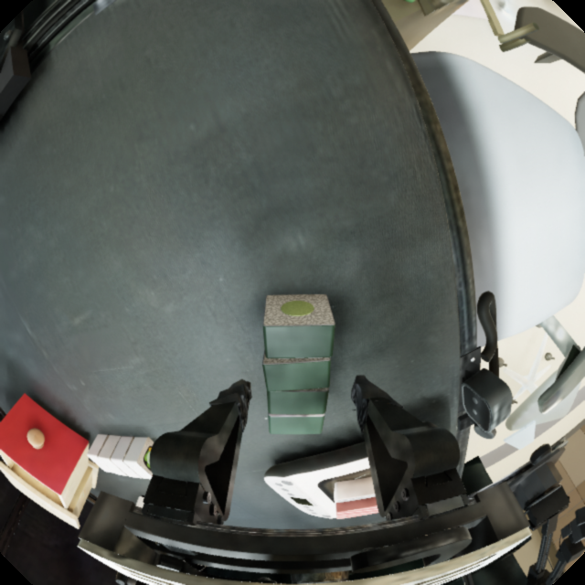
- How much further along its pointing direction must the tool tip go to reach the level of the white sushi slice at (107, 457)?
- 11 millimeters
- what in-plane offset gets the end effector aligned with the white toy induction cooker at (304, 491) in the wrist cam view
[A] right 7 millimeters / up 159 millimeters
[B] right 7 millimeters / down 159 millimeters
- [B]
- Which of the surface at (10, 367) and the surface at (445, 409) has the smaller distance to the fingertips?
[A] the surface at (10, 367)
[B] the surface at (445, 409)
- [B]
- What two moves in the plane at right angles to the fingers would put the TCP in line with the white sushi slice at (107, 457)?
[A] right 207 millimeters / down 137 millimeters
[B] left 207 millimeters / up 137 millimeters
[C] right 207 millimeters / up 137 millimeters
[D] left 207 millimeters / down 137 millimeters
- [D]
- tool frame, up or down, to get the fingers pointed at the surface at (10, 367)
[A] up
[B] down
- [B]
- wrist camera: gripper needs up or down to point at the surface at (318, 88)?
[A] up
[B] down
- [A]
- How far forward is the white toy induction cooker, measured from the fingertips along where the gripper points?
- 17 millimeters
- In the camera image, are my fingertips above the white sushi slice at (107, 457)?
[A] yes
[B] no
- [A]
